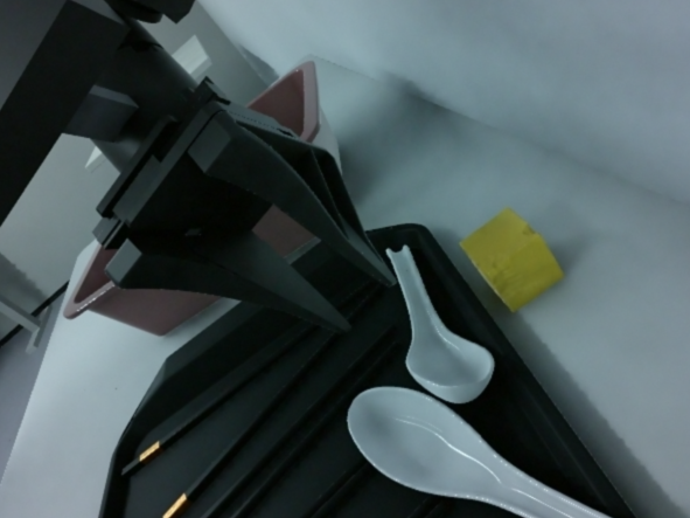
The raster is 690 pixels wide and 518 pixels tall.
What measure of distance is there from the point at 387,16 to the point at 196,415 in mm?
357

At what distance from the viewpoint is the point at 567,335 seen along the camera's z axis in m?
0.26

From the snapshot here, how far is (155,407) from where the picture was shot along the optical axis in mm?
418

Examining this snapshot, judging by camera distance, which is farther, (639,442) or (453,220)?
(453,220)

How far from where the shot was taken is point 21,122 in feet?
0.55

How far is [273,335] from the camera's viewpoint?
0.40m

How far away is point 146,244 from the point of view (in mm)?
211

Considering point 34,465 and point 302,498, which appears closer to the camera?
point 302,498

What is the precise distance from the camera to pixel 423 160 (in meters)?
0.46

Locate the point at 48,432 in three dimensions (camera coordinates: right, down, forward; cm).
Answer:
(-31.0, 18.1, 55.3)

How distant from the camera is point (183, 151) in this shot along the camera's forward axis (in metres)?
0.19

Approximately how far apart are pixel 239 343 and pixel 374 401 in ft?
0.56

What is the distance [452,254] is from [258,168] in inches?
7.07

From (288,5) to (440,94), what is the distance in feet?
1.41

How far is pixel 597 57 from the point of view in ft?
0.79

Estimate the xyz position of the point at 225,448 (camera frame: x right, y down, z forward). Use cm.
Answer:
(-7.7, 12.2, 34.2)

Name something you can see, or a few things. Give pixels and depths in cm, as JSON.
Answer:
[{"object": "yellow cube", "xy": [510, 267], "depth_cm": 27.1}, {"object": "white spoon", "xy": [448, 364], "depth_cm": 28.1}]

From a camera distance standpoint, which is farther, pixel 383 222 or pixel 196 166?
pixel 383 222
